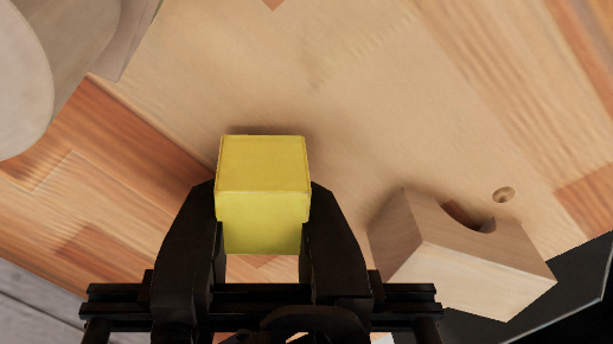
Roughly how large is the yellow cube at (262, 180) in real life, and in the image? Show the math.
True size ≈ 4.0 cm
Opposite edges: (262, 135), (262, 254)
Size in the image = 254 - 135 = 119 px
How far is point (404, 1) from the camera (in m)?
0.132
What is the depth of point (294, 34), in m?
0.138
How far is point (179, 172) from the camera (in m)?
0.171
